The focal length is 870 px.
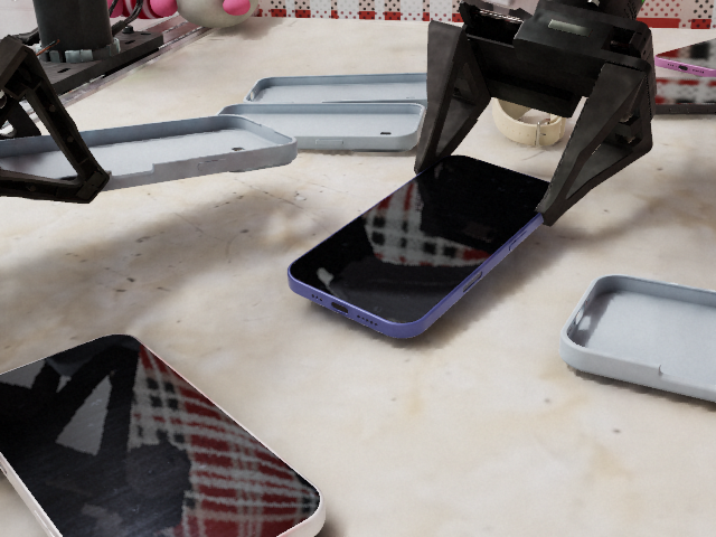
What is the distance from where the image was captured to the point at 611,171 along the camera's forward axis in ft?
1.48

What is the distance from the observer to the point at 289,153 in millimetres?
462

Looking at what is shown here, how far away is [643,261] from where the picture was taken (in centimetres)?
42.4

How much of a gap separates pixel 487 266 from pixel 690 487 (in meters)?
0.14

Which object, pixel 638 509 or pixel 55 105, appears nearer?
pixel 638 509

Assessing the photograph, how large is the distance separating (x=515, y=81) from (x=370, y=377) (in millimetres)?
222

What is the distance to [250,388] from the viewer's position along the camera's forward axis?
339 millimetres

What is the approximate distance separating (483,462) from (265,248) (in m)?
0.19

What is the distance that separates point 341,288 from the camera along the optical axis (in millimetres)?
376

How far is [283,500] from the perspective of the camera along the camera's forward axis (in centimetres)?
26.7

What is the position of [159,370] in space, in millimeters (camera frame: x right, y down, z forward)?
(-77, 40, 337)

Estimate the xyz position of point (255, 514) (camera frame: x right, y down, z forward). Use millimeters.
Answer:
(-31, 74, 262)

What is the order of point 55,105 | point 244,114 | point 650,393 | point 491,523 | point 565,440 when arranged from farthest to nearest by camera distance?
point 244,114, point 55,105, point 650,393, point 565,440, point 491,523

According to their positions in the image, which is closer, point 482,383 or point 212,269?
point 482,383

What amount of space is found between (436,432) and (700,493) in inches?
3.50

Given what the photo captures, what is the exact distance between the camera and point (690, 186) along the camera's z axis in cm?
50.5

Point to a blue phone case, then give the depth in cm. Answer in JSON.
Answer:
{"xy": [128, 161], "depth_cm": 44.7}

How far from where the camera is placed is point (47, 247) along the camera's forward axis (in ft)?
1.51
